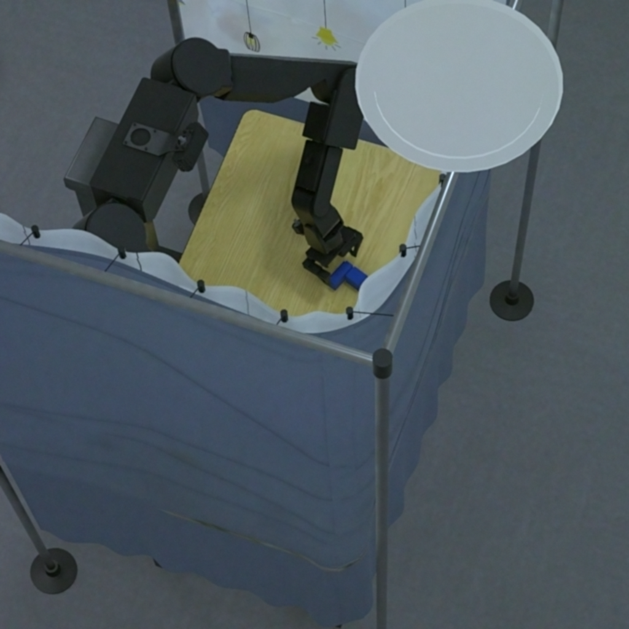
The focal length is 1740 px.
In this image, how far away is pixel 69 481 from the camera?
147.27 inches

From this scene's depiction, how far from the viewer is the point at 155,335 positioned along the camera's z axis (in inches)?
113.85

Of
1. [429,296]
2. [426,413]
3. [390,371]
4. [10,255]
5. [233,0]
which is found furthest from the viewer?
[426,413]

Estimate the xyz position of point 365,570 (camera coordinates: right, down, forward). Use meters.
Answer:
(0.109, 0.553, 3.761)

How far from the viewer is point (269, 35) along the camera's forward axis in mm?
3918

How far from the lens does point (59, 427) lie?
3.44 m

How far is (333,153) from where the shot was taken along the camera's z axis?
367.1 cm

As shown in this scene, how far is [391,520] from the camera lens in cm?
408.3

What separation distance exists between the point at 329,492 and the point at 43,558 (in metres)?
1.28

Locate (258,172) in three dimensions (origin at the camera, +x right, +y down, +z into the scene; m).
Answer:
(-0.131, -0.329, 4.051)

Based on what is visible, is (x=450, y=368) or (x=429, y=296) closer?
(x=429, y=296)

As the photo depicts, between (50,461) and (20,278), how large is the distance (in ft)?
3.02

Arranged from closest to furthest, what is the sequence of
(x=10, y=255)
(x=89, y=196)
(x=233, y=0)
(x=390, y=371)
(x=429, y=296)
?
(x=390, y=371)
(x=10, y=255)
(x=429, y=296)
(x=89, y=196)
(x=233, y=0)

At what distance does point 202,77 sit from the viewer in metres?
3.43

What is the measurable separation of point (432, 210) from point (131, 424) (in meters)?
0.89

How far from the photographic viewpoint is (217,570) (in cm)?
395.3

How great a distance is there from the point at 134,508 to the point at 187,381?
2.632ft

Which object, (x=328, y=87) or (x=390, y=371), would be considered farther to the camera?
(x=328, y=87)

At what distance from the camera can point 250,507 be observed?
3520 millimetres

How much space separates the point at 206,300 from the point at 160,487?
1.07 meters

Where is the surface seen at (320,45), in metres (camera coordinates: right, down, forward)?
(0.014, -0.598, 3.871)

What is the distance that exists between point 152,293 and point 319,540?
3.449ft

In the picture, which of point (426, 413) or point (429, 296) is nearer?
point (429, 296)
